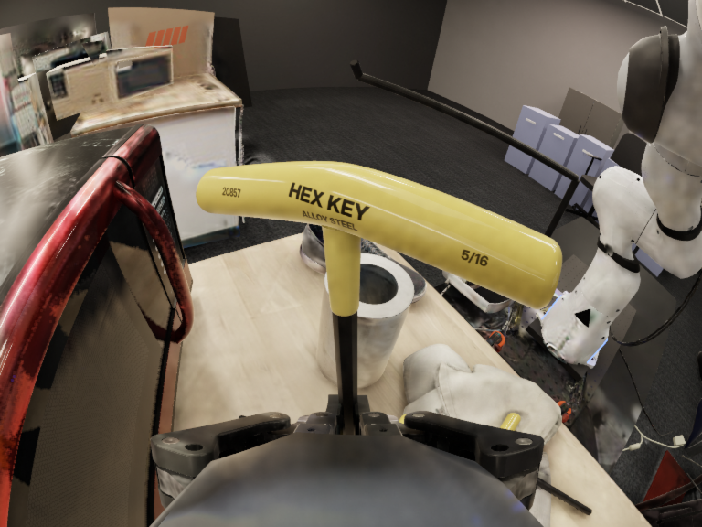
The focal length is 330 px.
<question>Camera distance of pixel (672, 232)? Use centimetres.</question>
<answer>~32.9cm</answer>
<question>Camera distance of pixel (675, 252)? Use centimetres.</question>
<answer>~34.6cm</answer>
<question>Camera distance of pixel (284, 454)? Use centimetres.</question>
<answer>~4.1cm</answer>
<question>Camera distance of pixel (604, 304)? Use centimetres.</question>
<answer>~48.9cm</answer>
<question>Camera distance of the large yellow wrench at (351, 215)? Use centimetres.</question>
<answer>~8.4cm</answer>
